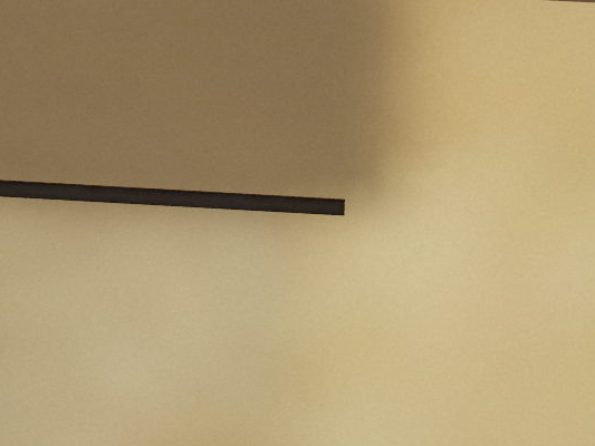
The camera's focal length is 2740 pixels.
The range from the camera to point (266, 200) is 395 centimeters.
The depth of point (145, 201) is 397 centimeters.
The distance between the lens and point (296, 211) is 396 centimeters.
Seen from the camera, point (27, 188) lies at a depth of 398 centimeters.
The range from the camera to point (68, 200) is 398 centimeters.
